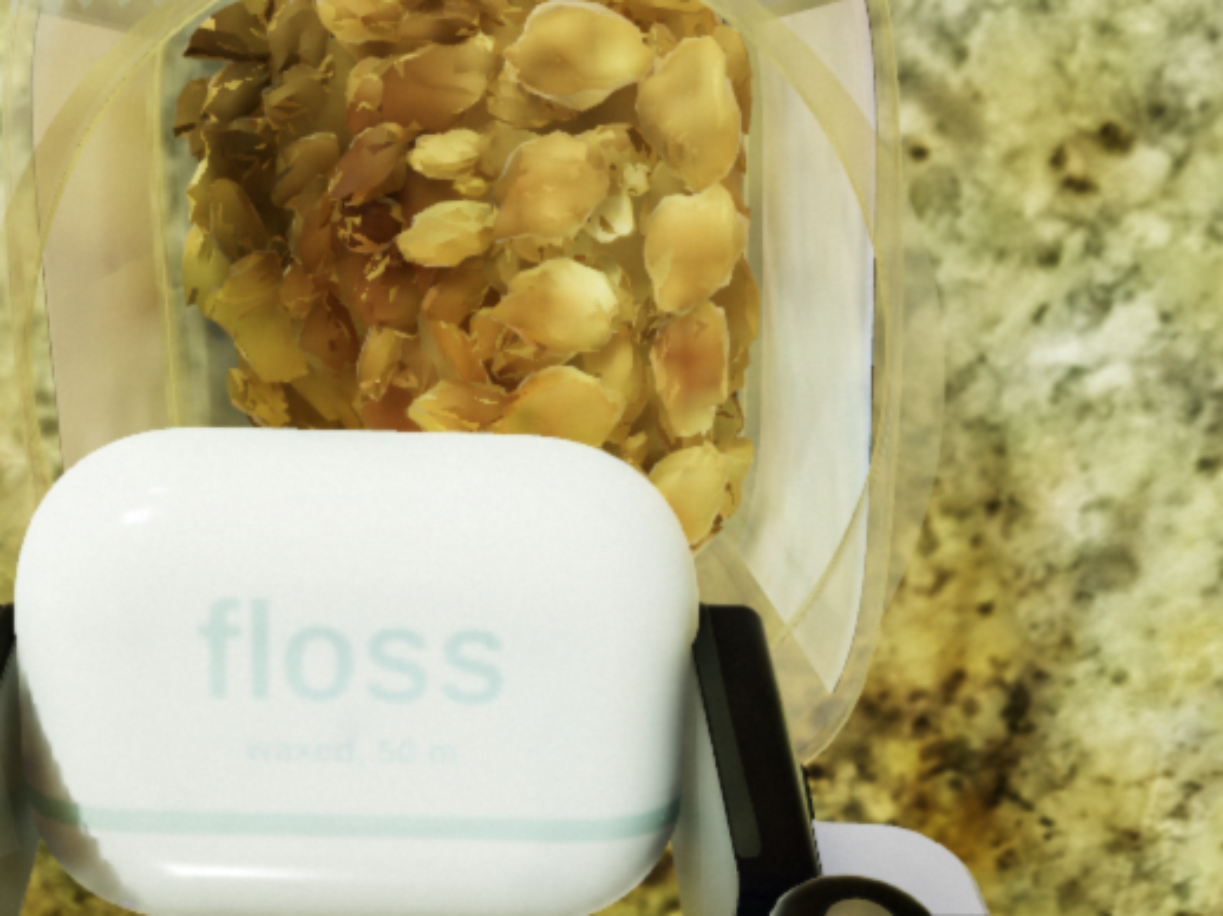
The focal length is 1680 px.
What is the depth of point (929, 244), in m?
0.34
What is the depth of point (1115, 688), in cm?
36.8
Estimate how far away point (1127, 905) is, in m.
0.38
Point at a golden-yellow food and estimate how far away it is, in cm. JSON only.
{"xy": [556, 291], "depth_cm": 29.6}
